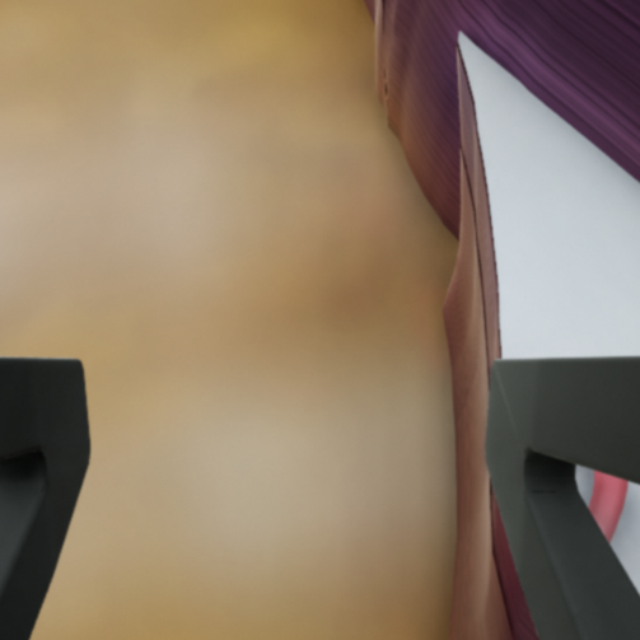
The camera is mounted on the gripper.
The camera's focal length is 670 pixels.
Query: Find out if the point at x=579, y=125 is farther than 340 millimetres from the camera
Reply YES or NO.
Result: NO
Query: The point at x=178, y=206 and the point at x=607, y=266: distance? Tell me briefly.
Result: Roughly 189 millimetres in a straight line.
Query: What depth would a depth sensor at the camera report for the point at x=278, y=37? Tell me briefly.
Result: 342 millimetres from the camera.
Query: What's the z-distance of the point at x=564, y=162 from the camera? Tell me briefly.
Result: It's about 185 millimetres away.
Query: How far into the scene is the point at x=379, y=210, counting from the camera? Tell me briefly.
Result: I'd estimate 297 millimetres.
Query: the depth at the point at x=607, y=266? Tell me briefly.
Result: 171 millimetres or so.
